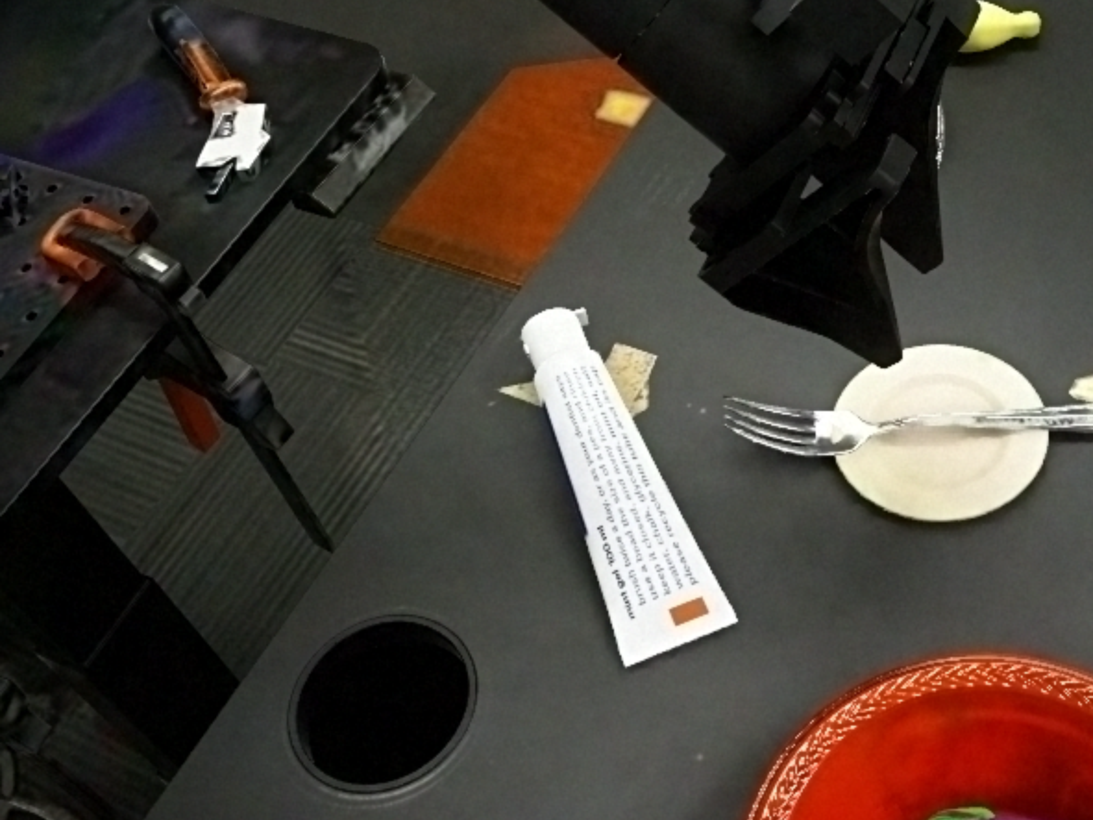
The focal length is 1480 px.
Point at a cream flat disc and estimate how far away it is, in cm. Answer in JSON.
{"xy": [986, 472], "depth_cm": 64.6}
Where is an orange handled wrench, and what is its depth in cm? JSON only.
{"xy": [241, 156], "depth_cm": 79.9}
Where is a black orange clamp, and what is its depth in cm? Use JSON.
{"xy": [195, 358], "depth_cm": 76.6}
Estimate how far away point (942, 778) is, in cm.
55.5
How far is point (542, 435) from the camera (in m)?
0.691
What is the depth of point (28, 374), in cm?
73.4
